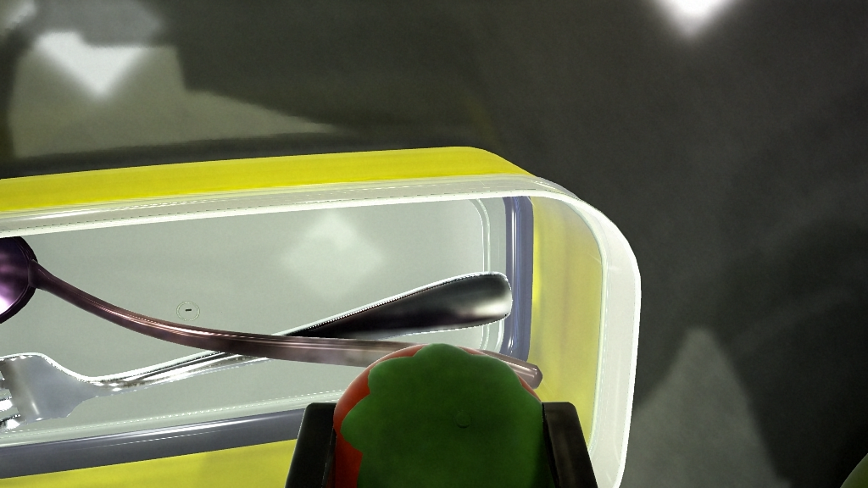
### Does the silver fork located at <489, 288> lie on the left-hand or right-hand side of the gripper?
right

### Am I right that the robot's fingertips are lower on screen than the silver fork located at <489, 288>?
yes

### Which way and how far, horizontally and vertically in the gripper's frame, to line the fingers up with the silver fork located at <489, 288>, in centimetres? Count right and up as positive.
(1.7, -1.5)

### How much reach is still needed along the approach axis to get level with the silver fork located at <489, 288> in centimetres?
9.6

